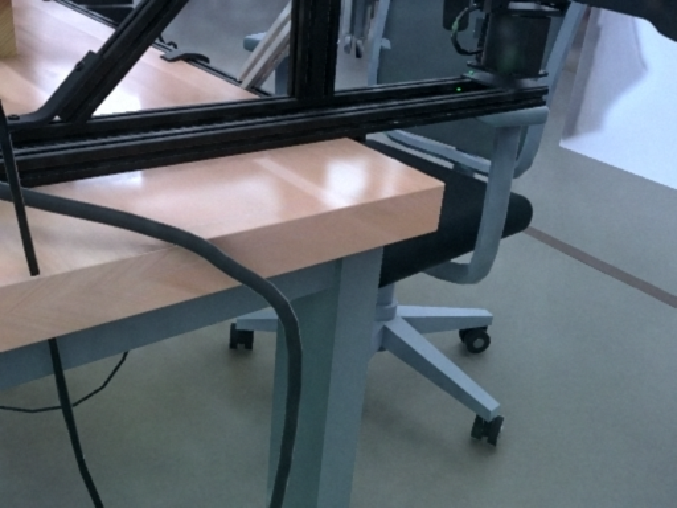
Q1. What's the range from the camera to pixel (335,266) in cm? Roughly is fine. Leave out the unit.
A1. 53

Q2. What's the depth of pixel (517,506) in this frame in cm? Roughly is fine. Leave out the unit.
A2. 139

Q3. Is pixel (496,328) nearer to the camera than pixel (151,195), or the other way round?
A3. pixel (151,195)

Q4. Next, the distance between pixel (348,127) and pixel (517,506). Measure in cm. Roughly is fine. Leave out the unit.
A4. 103

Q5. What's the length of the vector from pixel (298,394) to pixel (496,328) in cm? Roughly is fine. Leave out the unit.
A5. 157

